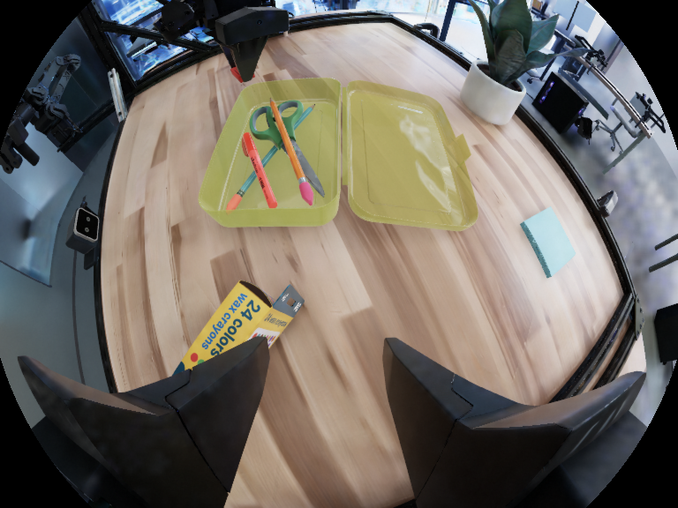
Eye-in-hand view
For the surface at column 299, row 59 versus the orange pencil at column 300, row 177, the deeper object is the surface at column 299, row 59.
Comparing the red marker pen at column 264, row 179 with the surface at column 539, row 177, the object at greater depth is the surface at column 539, row 177.
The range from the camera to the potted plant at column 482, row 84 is 10 in.
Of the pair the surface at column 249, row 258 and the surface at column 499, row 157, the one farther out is the surface at column 499, row 157.
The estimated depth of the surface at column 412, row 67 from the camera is 14 in.
